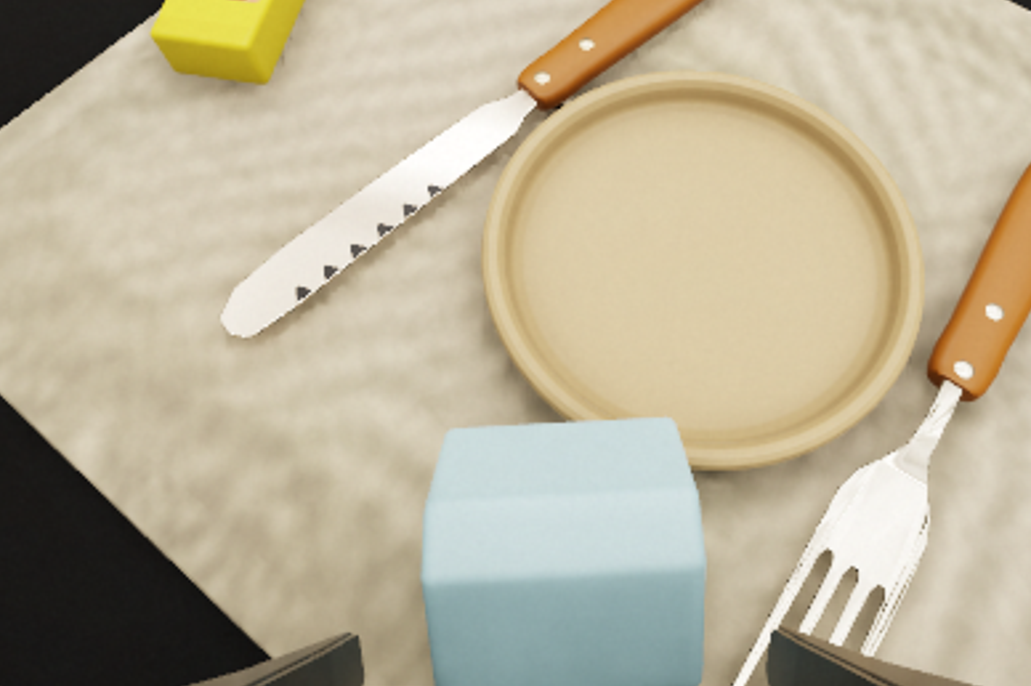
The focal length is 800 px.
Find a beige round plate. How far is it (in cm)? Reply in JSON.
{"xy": [734, 190], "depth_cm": 24.5}
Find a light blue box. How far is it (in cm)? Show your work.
Position in the image: (543, 570)
Edge pixels: (422, 569), (703, 553)
Apparent size = √((703 - 422)² + (569 - 553)²) = 281 px
True size ≈ 4.5 cm
Distance from the camera = focal length × true size / apparent size = 800 × 4.5 / 281 = 12.8 cm
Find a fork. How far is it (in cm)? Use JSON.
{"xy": [875, 530], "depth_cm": 20.1}
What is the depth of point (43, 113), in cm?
26.0
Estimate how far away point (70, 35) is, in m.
0.28
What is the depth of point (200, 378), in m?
0.22
